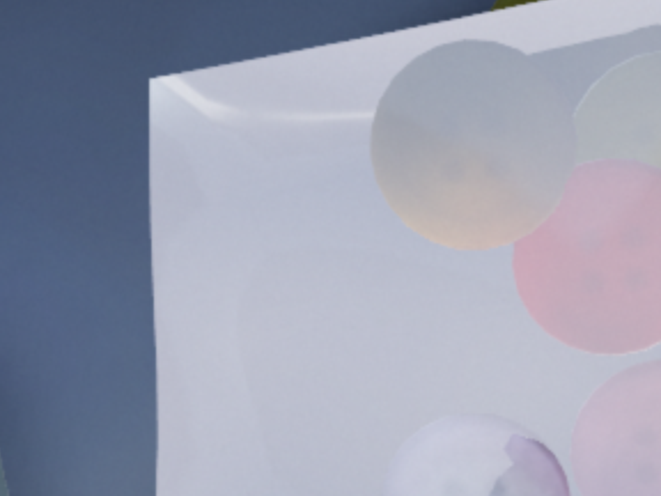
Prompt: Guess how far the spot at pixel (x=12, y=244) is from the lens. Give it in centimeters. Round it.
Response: 10 centimetres

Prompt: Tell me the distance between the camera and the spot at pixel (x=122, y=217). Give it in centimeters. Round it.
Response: 10 centimetres

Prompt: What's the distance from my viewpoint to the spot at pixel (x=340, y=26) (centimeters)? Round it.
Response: 9 centimetres

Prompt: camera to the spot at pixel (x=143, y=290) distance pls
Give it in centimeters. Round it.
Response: 10 centimetres

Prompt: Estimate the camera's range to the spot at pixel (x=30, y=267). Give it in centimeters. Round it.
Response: 10 centimetres

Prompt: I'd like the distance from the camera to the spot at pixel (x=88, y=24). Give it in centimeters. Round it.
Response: 9 centimetres

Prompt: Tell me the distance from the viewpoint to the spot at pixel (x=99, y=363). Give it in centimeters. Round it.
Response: 11 centimetres

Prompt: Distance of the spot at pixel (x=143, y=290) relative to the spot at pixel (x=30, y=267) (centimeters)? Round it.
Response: 1 centimetre

